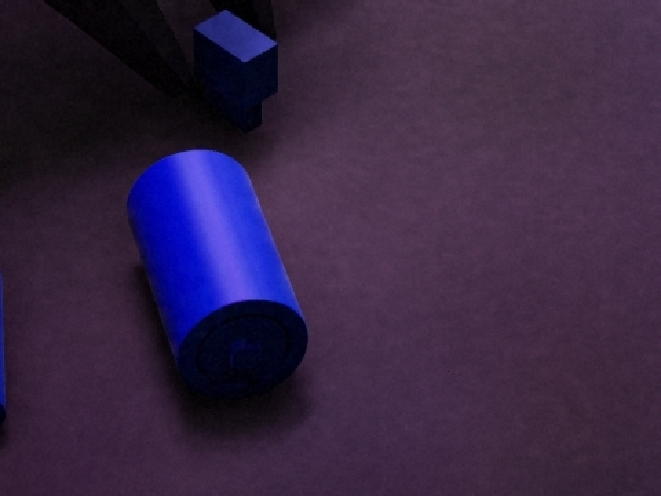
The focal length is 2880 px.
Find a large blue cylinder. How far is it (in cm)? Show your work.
Position in the image: (200, 299)
Endpoints: (168, 156), (260, 394)
Size in the image = sqrt((260 - 168)**2 + (394 - 156)**2) = 255 px
Real size ~ 6.6 cm
Depth = focal length * real size / size in the image = 2880 * 6.6 / 255 = 74.5 cm
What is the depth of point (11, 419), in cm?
70.3
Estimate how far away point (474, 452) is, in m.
0.692
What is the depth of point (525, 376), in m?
0.711
